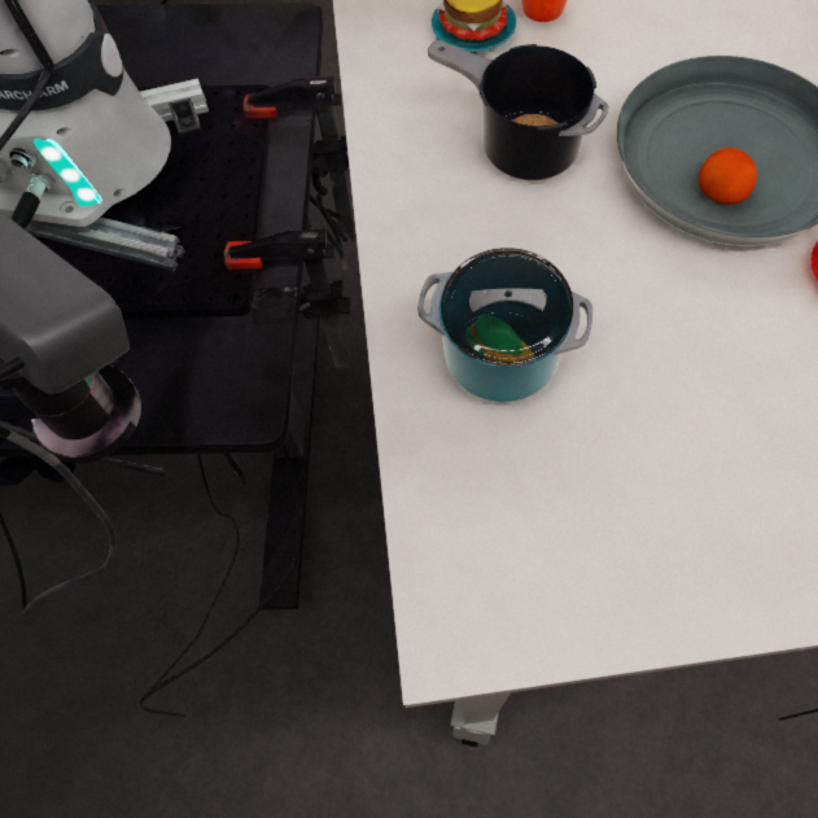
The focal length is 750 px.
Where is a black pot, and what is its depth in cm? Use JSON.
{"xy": [537, 149], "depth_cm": 74.9}
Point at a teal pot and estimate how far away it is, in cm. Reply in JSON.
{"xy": [514, 377], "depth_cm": 62.9}
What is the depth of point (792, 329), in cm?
71.9
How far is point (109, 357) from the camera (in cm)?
26.1
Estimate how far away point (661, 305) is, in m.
0.731
